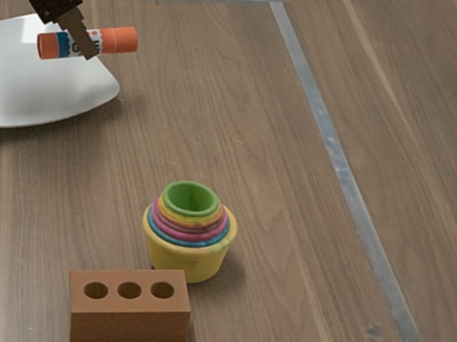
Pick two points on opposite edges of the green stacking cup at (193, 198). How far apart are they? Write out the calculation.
Physical size ≈ 5.1 cm
Edges: (162, 198), (217, 198)
Size in pixels = 217 − 162 = 55 px
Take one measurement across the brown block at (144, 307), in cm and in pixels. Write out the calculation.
Physical size ≈ 10.2 cm
Edges: (68, 307), (190, 307)
Size in pixels = 190 − 68 = 122 px
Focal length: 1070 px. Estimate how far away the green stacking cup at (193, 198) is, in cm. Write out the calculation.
Distance from the camera = focal length × physical size ÷ size in pixels = 1070 × 5.1 ÷ 55 = 99.2 cm
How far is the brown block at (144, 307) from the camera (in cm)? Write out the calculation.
Distance from the camera = focal length × physical size ÷ size in pixels = 1070 × 10.2 ÷ 122 = 89.5 cm
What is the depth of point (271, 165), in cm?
114.2
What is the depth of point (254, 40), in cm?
133.9
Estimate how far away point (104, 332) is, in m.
0.904
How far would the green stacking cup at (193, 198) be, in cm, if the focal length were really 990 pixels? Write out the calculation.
Distance from the camera = focal length × physical size ÷ size in pixels = 990 × 5.1 ÷ 55 = 91.8 cm
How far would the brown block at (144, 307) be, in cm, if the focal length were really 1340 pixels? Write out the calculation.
Distance from the camera = focal length × physical size ÷ size in pixels = 1340 × 10.2 ÷ 122 = 112.0 cm
